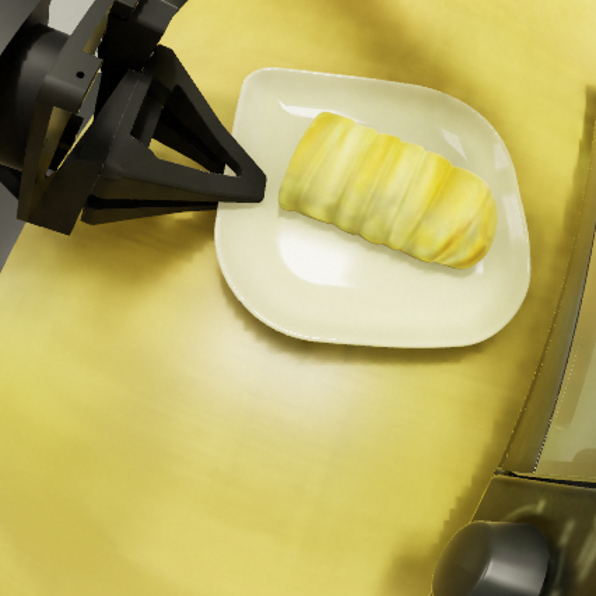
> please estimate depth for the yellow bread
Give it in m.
0.17
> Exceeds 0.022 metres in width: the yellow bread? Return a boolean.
True
